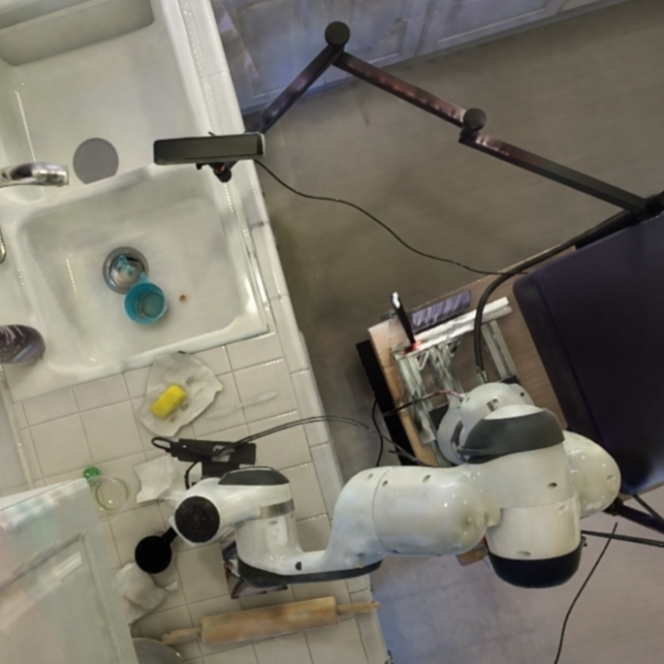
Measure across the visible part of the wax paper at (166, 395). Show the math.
Physical span ≈ 17.4 cm
Edge pixels: (141, 421), (200, 362)
Span in the image = √((200 − 141)² + (421 − 362)²) = 83 px
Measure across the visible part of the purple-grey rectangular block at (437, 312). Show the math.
Physical span ≈ 13.7 cm
Edge pixels: (413, 323), (470, 298)
Span in the image = √((470 − 413)² + (323 − 298)²) = 62 px
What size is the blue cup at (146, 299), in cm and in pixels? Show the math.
Physical span ≈ 9.7 cm
Edge pixels: (129, 317), (158, 287)
Span in the image = √((158 − 129)² + (317 − 287)²) = 42 px
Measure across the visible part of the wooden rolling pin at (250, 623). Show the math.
Physical span ≈ 45.0 cm
Edge pixels: (161, 638), (379, 603)
Span in the image = √((379 − 161)² + (638 − 603)²) = 221 px
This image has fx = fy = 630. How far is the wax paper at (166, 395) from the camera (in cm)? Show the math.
Distance from the camera = focal length × physical span / span in the image = 630 × 17.4 / 83 = 132.1 cm
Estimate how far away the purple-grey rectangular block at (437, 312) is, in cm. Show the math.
Distance from the camera = focal length × physical span / span in the image = 630 × 13.7 / 62 = 139.2 cm
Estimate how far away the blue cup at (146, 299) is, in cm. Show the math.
Distance from the camera = focal length × physical span / span in the image = 630 × 9.7 / 42 = 145.5 cm
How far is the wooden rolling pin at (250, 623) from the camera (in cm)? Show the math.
Distance from the camera = focal length × physical span / span in the image = 630 × 45.0 / 221 = 128.3 cm
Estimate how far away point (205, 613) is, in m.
1.315
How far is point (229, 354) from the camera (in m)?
1.294
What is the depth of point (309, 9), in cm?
162.3
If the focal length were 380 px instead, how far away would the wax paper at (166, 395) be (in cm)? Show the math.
Distance from the camera = focal length × physical span / span in the image = 380 × 17.4 / 83 = 79.7 cm
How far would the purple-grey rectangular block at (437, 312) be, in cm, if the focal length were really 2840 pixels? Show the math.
Distance from the camera = focal length × physical span / span in the image = 2840 × 13.7 / 62 = 627.5 cm
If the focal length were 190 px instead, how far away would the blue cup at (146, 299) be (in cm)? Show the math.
Distance from the camera = focal length × physical span / span in the image = 190 × 9.7 / 42 = 43.9 cm
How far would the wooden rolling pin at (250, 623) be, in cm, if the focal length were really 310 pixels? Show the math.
Distance from the camera = focal length × physical span / span in the image = 310 × 45.0 / 221 = 63.1 cm
